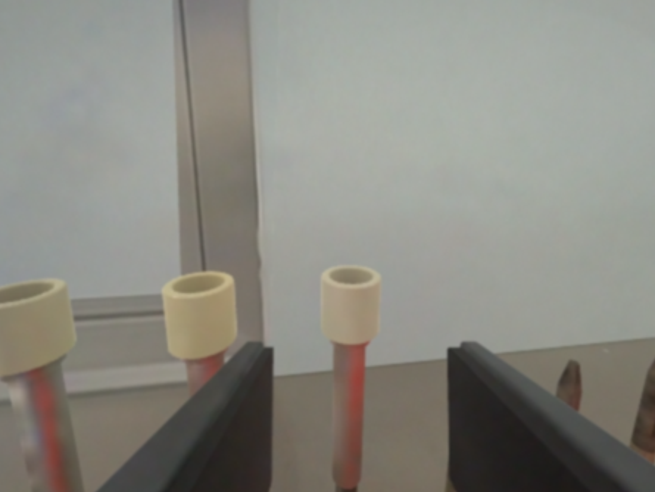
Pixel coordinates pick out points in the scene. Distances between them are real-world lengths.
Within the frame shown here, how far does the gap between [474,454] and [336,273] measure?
6.9 centimetres

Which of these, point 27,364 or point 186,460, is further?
point 27,364

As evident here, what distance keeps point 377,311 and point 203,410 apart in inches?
2.79

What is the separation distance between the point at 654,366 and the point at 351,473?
152 millimetres

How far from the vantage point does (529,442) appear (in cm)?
3.9

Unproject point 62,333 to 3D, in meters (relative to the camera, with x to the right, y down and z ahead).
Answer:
(-0.082, 0.028, 0.099)

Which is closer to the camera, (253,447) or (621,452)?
(621,452)

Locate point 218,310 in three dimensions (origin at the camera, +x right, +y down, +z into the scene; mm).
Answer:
(-33, 21, 97)

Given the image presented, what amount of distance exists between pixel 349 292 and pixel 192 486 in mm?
70

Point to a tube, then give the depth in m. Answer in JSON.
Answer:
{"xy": [349, 341], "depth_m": 0.103}

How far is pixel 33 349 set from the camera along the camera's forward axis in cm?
9.2

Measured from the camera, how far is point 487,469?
50 millimetres

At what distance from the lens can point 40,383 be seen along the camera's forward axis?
9.9 cm

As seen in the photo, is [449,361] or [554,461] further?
[449,361]

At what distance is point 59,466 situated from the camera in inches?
4.24

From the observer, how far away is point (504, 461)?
4.5 centimetres

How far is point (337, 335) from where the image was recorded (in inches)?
4.07

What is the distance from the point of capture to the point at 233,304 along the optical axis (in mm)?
103
